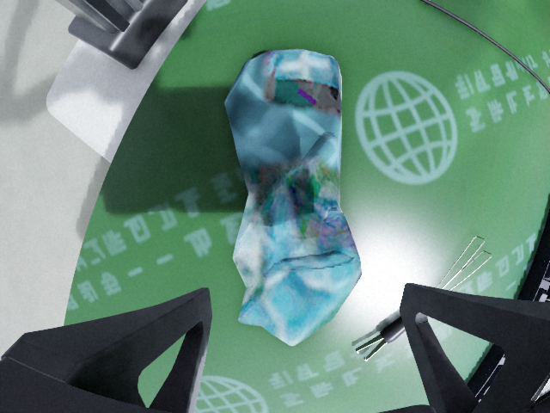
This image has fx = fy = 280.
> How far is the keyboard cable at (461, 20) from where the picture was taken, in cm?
Close to 15.4 centimeters.
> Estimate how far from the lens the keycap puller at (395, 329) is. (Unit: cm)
Depth: 17.9 centimeters.
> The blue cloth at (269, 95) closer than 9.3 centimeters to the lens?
No.
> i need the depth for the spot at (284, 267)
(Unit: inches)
The depth is 6.6 inches.
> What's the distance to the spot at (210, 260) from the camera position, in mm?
The depth is 182 millimeters.
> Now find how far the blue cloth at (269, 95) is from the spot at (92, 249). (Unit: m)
Estimated: 0.172 meters.
